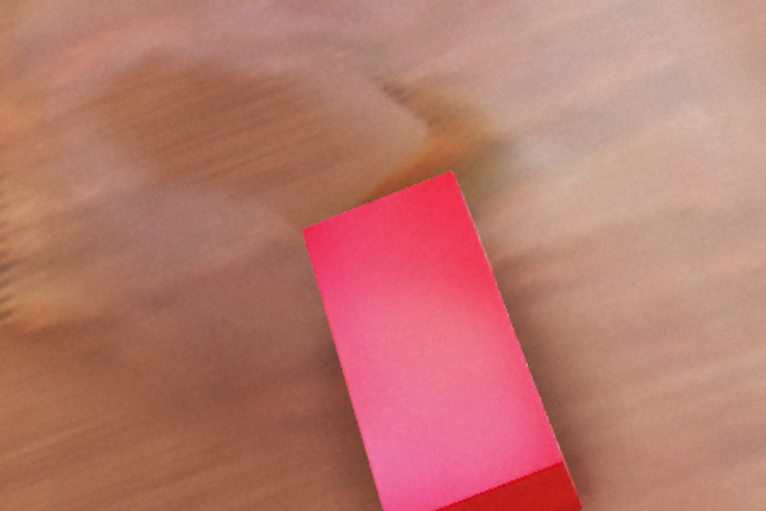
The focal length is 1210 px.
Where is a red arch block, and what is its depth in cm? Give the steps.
Pixel: (421, 390)
Endpoints: (352, 402), (517, 339)
Span in pixels = sqrt((517 - 352)^2 + (402 - 339)^2) = 177 px
Actual span: about 2.9 cm
Distance from the camera = focal length * actual span / span in pixels = 1210 * 2.9 / 177 = 19.8 cm
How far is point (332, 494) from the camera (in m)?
0.223
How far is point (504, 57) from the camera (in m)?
0.262
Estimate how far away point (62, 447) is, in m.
0.239
